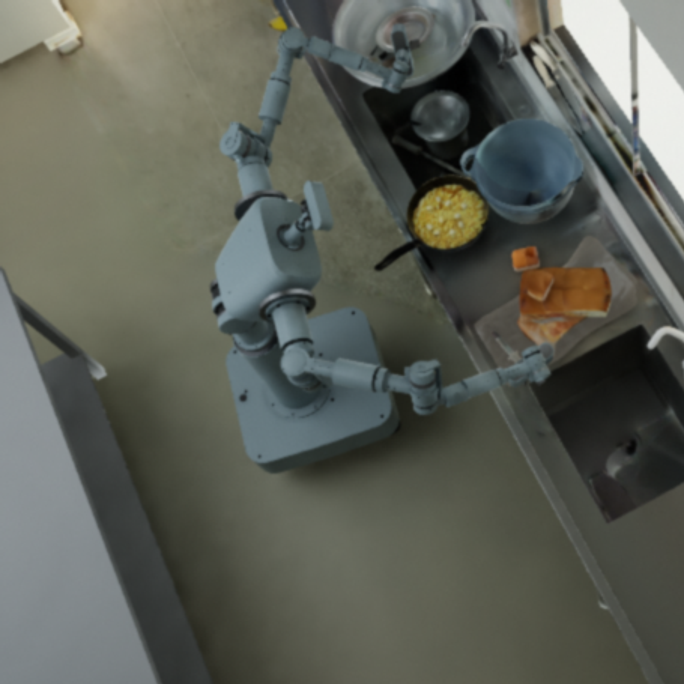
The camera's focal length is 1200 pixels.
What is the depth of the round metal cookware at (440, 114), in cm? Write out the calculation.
Actual span ~ 20.9 cm
Edges: (419, 136), (459, 96)
Apparent span = sqrt((459 - 419)**2 + (136 - 96)**2) = 57 px
Depth = focal length * actual span / apparent span = 1200 * 20.9 / 57 = 440.0 cm
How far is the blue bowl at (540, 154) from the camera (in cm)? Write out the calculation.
Actual span ~ 31.9 cm
Edges: (485, 195), (565, 133)
Apparent span = sqrt((565 - 485)**2 + (195 - 133)**2) = 101 px
Depth = focal length * actual span / apparent span = 1200 * 31.9 / 101 = 379.0 cm
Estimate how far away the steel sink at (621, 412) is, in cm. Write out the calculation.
Actual span ~ 52.7 cm
Edges: (587, 352), (667, 492)
Apparent span = sqrt((667 - 587)**2 + (492 - 352)**2) = 161 px
Depth = focal length * actual span / apparent span = 1200 * 52.7 / 161 = 392.8 cm
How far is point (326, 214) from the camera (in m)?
3.335
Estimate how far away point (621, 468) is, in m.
3.872
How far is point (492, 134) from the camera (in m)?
3.817
